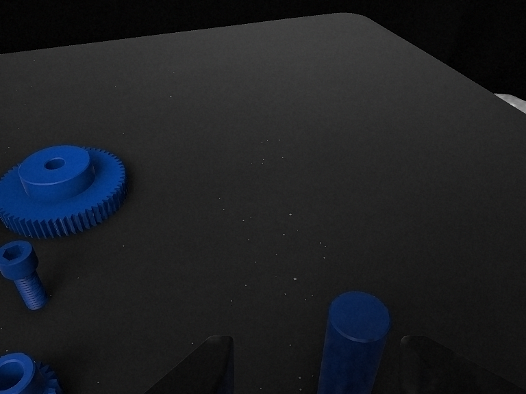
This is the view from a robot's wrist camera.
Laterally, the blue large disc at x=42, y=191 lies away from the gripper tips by 0.112 meters to the left.
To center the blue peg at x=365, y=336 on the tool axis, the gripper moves 0.016 meters to the right and 0.012 meters down.
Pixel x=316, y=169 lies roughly 0.179 meters from the fingertips.
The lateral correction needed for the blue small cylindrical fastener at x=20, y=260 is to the left.
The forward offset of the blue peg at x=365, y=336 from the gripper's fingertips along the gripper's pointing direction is 0.031 meters.
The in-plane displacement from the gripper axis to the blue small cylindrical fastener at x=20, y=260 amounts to 0.096 meters to the left and 0.011 meters down.
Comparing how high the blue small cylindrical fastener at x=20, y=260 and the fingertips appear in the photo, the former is higher.
